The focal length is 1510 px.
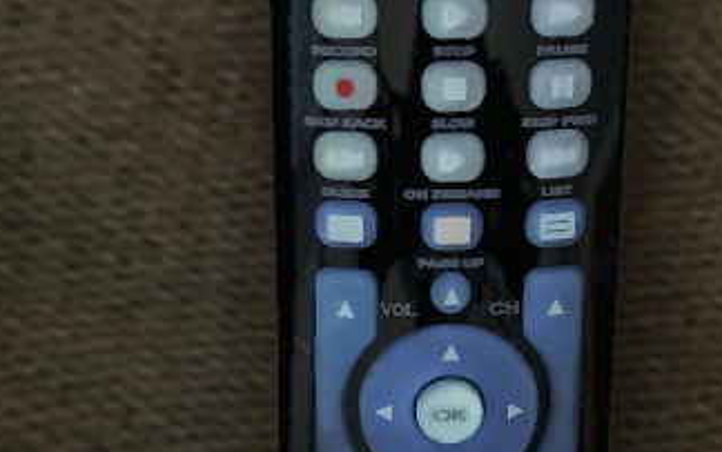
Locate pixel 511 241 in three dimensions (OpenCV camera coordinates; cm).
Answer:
(2.0, 0.2, 20.5)

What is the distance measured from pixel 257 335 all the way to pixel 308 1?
0.065 metres

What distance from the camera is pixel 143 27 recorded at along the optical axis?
8.69 inches

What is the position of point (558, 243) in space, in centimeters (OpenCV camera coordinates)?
(2.7, 0.2, 20.5)

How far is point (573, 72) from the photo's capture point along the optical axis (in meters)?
0.199

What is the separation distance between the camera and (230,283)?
0.238 m

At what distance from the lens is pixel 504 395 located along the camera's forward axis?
210 mm

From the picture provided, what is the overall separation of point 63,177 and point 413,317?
60 millimetres

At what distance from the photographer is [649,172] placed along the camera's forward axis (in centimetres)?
23.7

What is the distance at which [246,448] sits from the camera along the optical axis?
246 mm

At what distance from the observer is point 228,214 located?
0.233m

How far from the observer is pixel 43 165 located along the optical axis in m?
0.226

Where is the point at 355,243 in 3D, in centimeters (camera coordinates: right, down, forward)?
(-0.1, 0.2, 20.3)

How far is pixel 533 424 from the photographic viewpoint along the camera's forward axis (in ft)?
0.696
